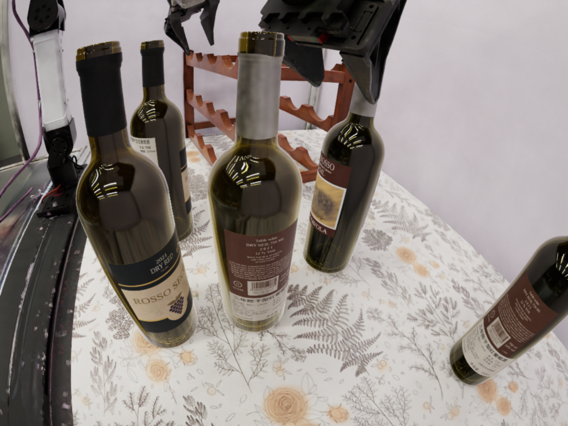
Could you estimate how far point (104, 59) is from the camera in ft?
0.350

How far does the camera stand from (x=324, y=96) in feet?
2.891

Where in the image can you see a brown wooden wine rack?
(212, 64)

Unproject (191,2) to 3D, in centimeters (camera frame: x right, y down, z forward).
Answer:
(-15.1, -34.4, 31.8)

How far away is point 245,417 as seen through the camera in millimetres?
205

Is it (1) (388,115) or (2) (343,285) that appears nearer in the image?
(2) (343,285)

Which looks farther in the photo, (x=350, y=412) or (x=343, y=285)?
(x=343, y=285)

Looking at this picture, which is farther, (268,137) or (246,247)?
(246,247)

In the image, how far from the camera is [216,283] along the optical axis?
34.2cm

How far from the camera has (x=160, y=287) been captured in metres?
0.196

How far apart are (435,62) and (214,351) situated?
673 millimetres

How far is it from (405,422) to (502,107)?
0.529 metres

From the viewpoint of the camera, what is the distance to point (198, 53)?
529 mm

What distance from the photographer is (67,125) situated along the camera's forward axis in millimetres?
375

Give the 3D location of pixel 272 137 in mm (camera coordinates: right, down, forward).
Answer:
(-8, -50, 170)

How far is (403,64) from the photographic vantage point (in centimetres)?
53.9

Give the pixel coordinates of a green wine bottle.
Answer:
(351,196)

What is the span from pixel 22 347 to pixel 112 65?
0.361 meters

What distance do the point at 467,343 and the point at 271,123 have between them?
314mm
